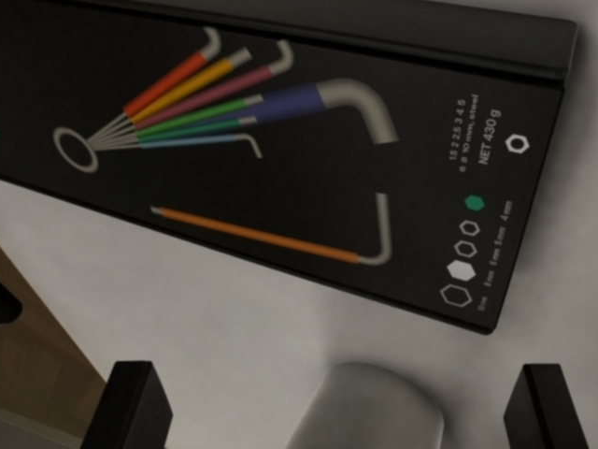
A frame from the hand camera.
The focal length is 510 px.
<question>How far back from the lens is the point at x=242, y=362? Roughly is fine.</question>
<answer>32 centimetres</answer>
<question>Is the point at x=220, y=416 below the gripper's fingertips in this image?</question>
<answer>Yes</answer>
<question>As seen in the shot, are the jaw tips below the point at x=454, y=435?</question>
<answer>No</answer>
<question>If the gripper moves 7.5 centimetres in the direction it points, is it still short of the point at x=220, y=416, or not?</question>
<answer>Yes</answer>
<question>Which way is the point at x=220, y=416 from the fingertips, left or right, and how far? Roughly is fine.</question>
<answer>9 centimetres to the left</answer>
